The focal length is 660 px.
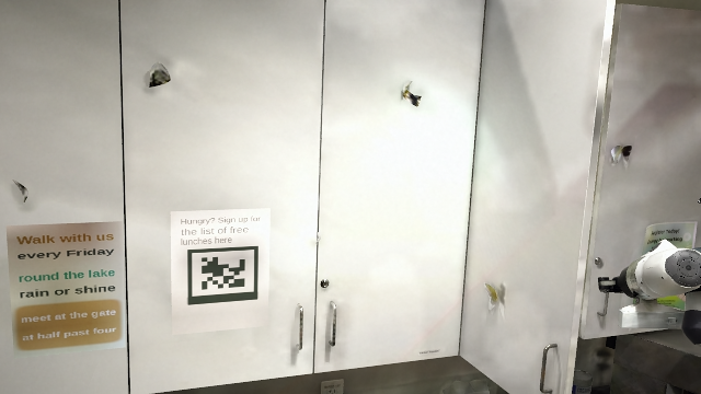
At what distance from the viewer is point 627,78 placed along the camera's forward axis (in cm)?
173.6

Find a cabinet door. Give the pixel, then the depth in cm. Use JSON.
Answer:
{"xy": [532, 64], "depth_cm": 140.2}

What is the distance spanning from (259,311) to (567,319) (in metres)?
0.67

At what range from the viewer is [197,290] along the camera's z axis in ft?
4.74

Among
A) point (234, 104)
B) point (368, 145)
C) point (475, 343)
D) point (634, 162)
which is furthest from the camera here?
point (634, 162)

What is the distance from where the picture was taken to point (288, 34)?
1.41 metres

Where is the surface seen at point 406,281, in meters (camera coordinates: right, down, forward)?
(0.140, 0.210, 1.625)

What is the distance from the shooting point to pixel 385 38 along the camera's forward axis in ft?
4.87

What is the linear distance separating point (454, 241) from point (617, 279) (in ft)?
1.30

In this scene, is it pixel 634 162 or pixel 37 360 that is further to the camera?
pixel 634 162

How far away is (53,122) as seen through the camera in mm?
1282

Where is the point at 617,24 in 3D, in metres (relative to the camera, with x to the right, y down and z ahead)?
(0.692, -0.448, 1.703)

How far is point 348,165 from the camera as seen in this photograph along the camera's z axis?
1513 millimetres

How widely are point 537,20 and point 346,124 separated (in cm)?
46.6

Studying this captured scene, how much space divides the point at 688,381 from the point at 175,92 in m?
1.57

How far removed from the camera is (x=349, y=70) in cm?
147.0

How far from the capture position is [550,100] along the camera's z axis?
1354 millimetres

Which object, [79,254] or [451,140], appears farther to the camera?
[451,140]
